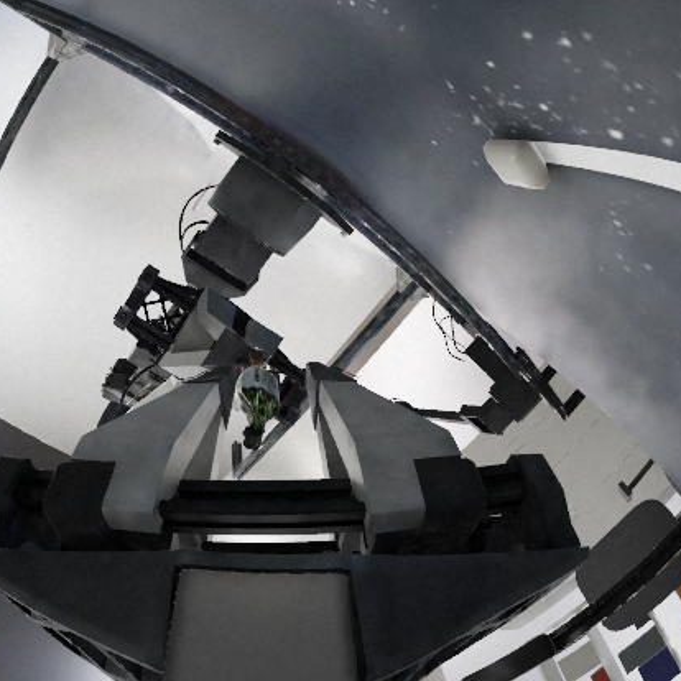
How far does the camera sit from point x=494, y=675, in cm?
approx. 23.6cm
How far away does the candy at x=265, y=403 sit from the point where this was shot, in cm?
approx. 15.4cm
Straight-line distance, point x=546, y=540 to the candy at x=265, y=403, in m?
approx. 0.115m
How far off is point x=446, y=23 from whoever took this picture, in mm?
approx. 74mm
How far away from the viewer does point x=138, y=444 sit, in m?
approx. 0.074m
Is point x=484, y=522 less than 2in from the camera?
no
